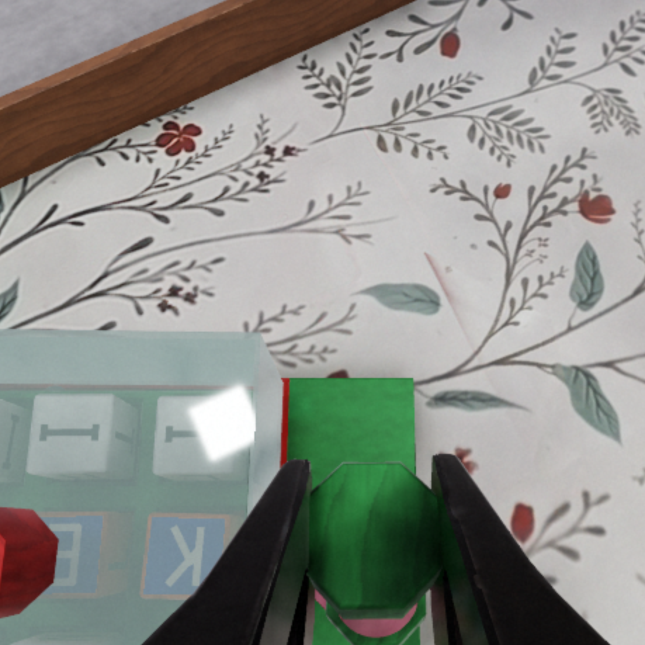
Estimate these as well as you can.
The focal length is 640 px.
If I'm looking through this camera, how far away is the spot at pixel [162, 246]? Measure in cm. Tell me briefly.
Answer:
I'd say 21.6 cm.
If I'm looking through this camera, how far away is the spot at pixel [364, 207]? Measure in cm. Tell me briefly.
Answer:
I'd say 21.8 cm.
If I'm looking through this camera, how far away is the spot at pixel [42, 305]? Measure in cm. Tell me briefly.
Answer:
I'd say 21.2 cm.
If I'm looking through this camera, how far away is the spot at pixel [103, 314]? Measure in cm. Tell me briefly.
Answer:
I'd say 21.0 cm.
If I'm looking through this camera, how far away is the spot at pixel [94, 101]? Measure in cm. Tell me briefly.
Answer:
I'd say 21.2 cm.
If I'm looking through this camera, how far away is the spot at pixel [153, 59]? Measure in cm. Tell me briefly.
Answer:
I'd say 20.9 cm.
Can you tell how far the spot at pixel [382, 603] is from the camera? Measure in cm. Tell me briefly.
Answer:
I'd say 8.6 cm.
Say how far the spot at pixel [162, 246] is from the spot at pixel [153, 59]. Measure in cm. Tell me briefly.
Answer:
Around 5.6 cm, point to point.
